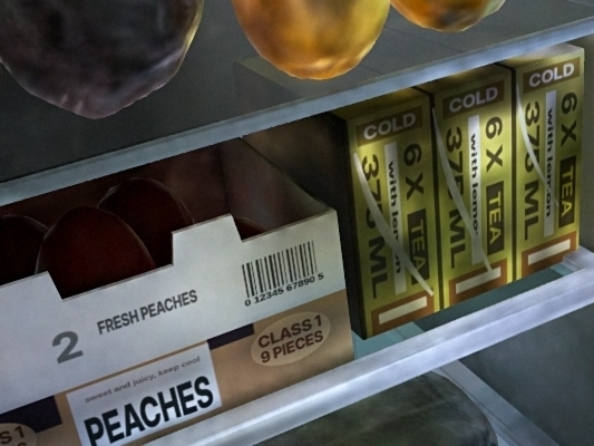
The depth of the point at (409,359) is 533 millimeters.
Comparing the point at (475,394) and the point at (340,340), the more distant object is the point at (475,394).
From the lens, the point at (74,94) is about 389 millimeters away.
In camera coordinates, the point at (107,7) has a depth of 367 millimeters.
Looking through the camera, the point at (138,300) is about 470 millimeters away.
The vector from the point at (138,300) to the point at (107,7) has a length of 160 millimeters.
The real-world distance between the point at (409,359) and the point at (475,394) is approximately 263 millimeters.
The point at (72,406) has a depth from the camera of 475 millimeters.
